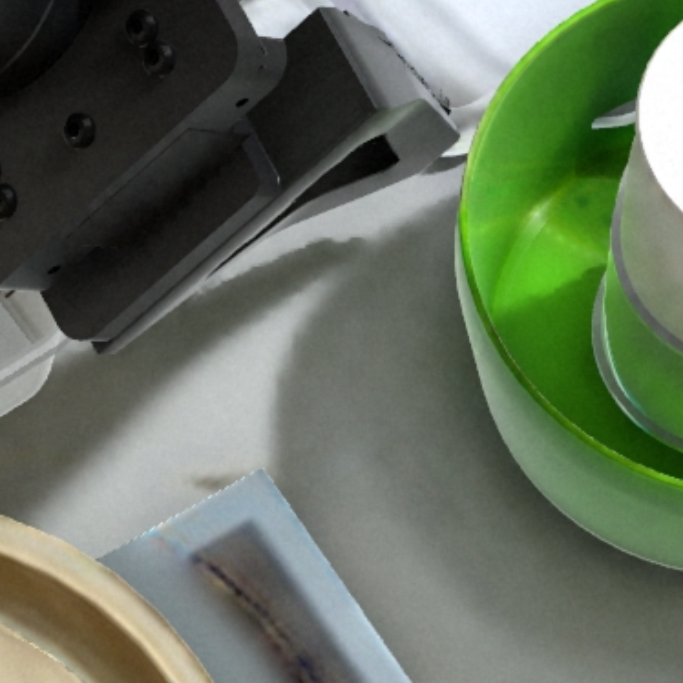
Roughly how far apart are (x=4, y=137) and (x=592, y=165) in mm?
137

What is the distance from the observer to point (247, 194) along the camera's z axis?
2.735 feet

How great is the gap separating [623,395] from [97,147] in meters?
0.128

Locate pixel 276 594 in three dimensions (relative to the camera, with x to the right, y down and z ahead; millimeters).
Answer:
(-11, 42, 872)

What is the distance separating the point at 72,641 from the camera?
0.859 m

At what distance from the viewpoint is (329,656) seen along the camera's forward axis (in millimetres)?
868

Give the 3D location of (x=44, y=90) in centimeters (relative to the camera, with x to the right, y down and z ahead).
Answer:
(-4.7, -4.0, 83.2)

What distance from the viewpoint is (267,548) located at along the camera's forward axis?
0.875 metres

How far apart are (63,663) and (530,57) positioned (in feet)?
0.427

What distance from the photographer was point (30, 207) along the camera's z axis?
0.833 metres

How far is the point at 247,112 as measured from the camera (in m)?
0.841

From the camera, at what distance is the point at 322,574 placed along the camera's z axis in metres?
0.874

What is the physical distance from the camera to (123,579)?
872 millimetres

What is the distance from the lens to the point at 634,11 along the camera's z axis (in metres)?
0.901

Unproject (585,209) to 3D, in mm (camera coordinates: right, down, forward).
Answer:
(43, -23, 928)

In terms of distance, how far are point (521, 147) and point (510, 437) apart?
5.2 centimetres
